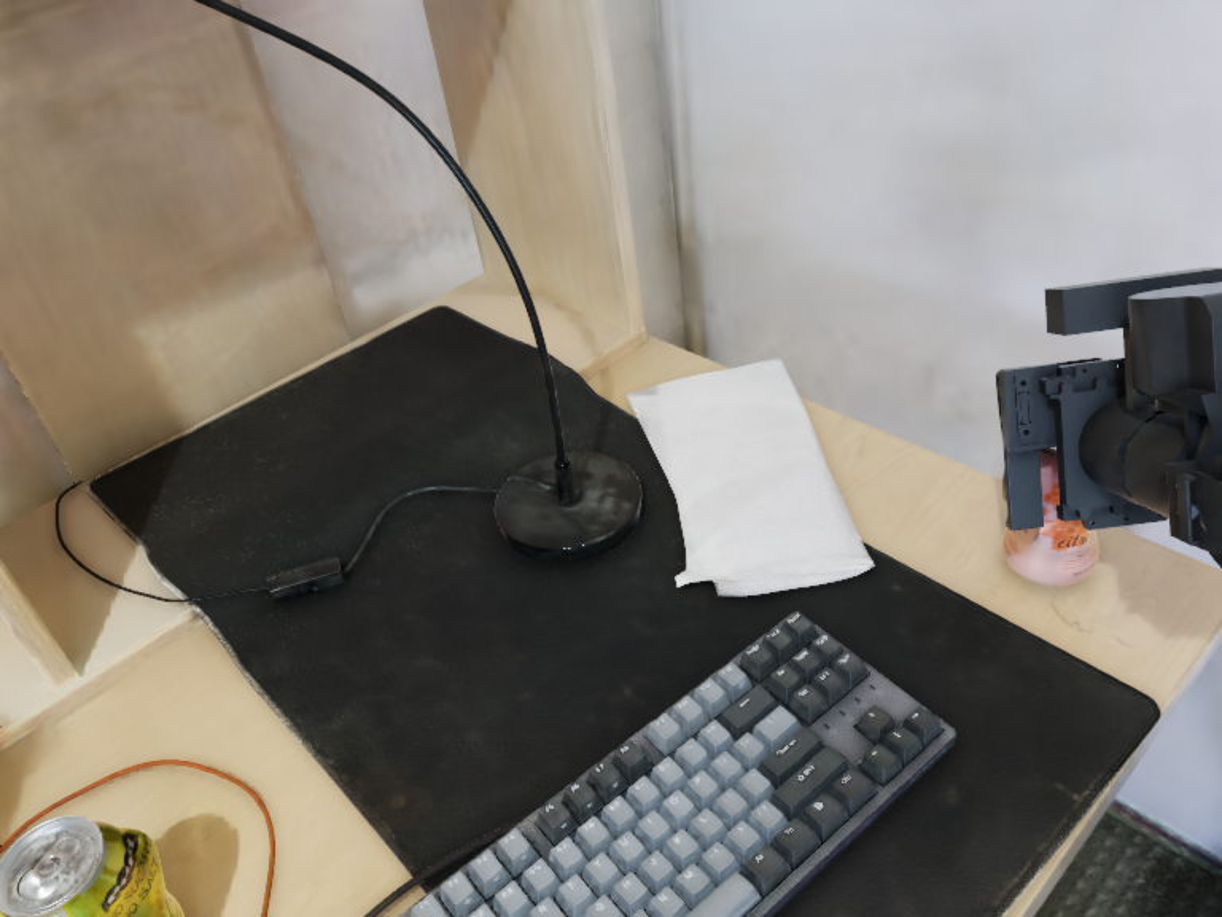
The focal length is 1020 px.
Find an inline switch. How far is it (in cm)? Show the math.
Pixel: (282, 589)
Edges: (269, 590), (340, 570)
Apparent size = sqrt((340 - 269)^2 + (590 - 570)^2) = 74 px
Real size: about 5.5 cm
Depth = focal length * real size / apparent size = 1020 * 5.5 / 74 = 75.8 cm
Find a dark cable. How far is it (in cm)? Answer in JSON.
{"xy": [473, 844], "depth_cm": 61.4}
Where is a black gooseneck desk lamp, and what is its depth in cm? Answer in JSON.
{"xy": [559, 508], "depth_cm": 82.9}
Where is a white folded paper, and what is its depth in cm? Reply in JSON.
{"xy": [753, 432], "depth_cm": 90.1}
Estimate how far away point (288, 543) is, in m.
0.838
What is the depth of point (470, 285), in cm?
116.9
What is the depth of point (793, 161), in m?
1.253
